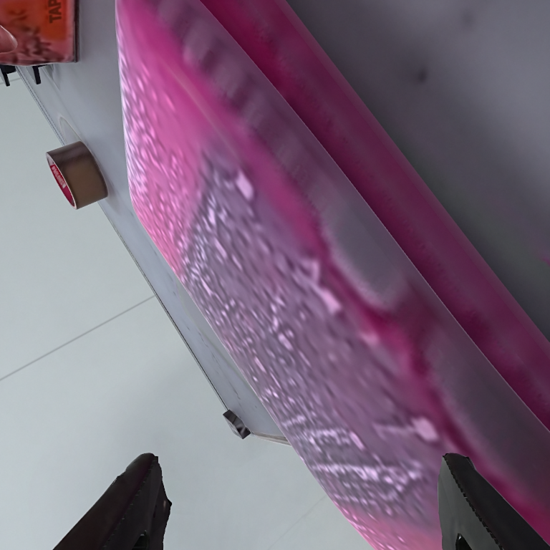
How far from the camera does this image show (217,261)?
0.226 m

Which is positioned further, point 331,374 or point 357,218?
point 331,374

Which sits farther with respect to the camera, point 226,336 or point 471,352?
point 226,336

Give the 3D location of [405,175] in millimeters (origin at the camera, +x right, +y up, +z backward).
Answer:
(51, 39, -171)

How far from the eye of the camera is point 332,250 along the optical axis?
0.149m

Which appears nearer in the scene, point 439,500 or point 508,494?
point 439,500

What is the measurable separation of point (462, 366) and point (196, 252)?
0.154m

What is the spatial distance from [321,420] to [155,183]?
0.506 feet

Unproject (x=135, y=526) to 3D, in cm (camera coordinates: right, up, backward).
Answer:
(-2.6, -4.6, -8.1)

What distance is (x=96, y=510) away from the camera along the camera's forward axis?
7.7 cm

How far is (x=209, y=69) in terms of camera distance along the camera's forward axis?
0.162 meters

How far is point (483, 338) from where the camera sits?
164 mm

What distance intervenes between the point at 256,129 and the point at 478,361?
4.31 inches

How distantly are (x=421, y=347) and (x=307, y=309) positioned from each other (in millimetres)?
47

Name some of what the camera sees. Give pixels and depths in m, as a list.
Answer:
- brown packing tape roll [74, 180]: 0.623 m

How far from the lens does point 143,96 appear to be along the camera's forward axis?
0.657ft

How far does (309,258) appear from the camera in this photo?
15.6cm

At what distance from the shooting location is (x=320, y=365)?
0.612 feet
